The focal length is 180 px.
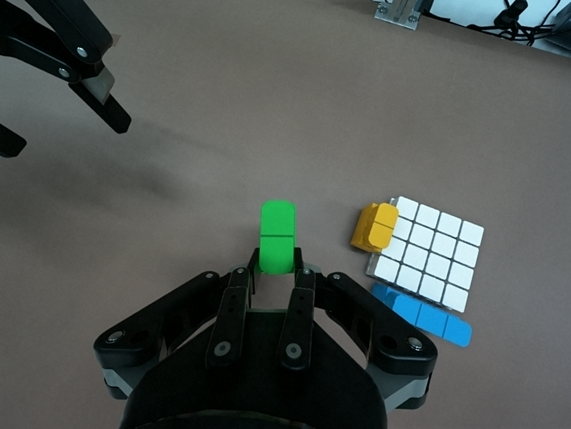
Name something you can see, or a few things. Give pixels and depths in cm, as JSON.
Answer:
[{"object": "blue block", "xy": [439, 322], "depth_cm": 21.4}, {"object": "green block", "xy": [283, 225], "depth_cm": 14.8}, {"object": "yellow block", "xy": [371, 230], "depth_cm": 23.6}, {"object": "black cable connector", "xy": [511, 14], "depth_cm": 35.3}]

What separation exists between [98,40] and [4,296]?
17.34 inches

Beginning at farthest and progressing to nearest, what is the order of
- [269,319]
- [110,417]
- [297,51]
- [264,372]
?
[297,51]
[110,417]
[269,319]
[264,372]

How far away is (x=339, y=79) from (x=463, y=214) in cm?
31.9

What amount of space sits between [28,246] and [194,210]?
27.5 cm

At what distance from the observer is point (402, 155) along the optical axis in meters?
0.31

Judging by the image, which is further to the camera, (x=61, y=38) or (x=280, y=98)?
(x=280, y=98)

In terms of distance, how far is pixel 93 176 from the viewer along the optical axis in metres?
0.32

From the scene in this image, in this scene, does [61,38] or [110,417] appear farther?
[110,417]

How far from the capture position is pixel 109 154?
1.070 feet

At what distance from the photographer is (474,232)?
26.2 centimetres

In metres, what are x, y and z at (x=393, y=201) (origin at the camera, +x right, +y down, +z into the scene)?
(0.171, -0.021, 0.289)

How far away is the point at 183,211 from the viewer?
11.97 inches

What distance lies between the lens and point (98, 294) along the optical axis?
28.3 cm

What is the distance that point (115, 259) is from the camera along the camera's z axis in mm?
292

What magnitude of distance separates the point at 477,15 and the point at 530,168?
344 millimetres

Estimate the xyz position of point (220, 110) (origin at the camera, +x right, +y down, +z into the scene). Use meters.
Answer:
(-0.120, -0.193, 0.338)

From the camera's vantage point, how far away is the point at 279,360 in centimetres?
6.2
